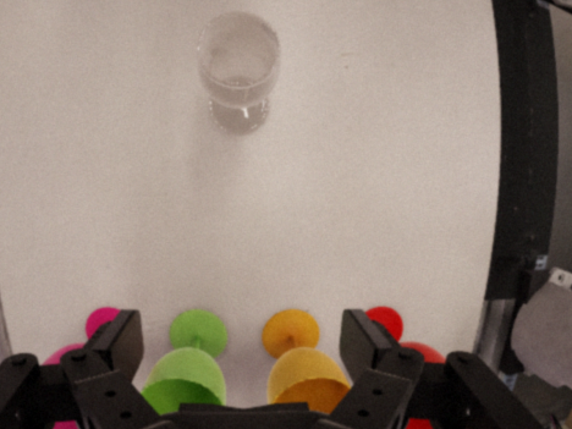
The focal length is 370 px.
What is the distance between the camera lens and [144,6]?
1.265 ft

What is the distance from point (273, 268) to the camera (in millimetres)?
447

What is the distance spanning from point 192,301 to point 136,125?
226 mm

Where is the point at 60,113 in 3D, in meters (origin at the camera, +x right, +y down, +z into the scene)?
(-0.273, -0.133, 0.389)

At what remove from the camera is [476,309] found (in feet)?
1.622

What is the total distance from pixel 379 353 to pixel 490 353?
0.554 m

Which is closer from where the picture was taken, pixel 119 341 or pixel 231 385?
pixel 119 341

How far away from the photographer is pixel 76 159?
1.310 feet

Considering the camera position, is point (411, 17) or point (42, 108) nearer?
point (42, 108)

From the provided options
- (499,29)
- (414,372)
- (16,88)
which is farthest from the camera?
(499,29)

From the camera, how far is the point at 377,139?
17.42 inches

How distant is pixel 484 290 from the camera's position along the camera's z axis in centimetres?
49.2

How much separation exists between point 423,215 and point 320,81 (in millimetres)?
212

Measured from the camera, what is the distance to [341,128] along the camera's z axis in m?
0.435

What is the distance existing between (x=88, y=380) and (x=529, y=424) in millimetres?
105

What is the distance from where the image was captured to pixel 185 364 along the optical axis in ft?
0.992

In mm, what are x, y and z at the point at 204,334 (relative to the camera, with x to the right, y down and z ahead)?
(-101, 150, 440)

